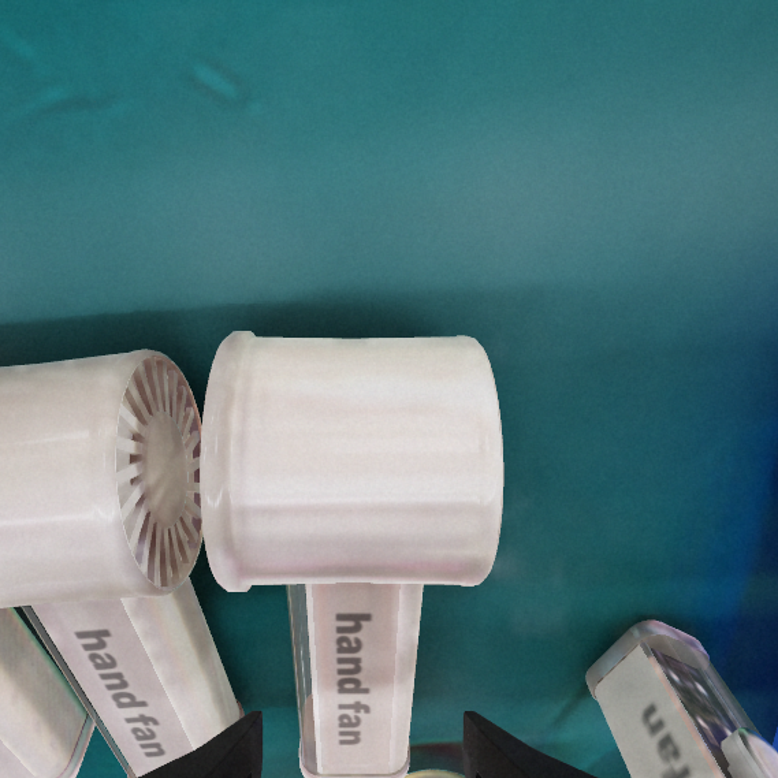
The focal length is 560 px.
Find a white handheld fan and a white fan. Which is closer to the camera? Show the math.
White handheld fan: at (302, 435), depth ≈ 10.6 cm
White fan: at (647, 715), depth ≈ 17.6 cm
Comparison: 10.6 < 17.6
Closer to the camera: white handheld fan
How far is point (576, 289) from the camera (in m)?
0.15
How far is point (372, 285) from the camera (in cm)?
14.7
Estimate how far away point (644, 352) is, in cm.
15.5
